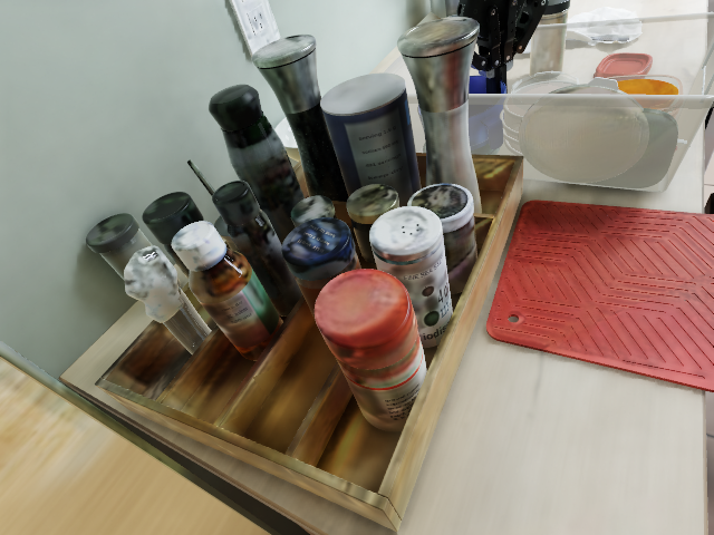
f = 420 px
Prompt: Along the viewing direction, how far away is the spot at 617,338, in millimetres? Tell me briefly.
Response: Roughly 325 millimetres from the viewpoint.

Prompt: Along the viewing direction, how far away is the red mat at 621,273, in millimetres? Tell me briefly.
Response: Roughly 365 millimetres from the viewpoint.

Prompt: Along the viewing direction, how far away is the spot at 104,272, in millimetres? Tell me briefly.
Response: Roughly 462 millimetres from the viewpoint.

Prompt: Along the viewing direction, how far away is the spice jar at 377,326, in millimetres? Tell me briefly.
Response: Roughly 241 millimetres from the viewpoint.

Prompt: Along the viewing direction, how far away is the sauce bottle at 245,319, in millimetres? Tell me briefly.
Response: Roughly 327 millimetres from the viewpoint.

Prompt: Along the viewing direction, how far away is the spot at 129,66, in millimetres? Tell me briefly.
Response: Roughly 442 millimetres from the viewpoint.

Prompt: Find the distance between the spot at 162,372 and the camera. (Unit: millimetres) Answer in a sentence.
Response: Its depth is about 383 millimetres.

